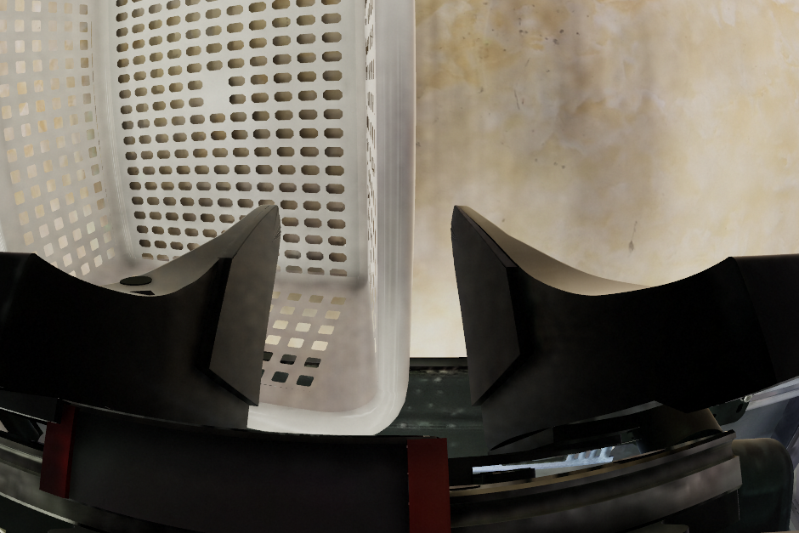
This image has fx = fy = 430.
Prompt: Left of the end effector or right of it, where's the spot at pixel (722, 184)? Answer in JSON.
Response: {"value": "right"}

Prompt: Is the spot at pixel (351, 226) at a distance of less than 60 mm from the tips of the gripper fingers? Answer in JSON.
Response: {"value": false}

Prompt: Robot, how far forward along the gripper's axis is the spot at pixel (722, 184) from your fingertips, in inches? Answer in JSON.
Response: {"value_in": 2.3}

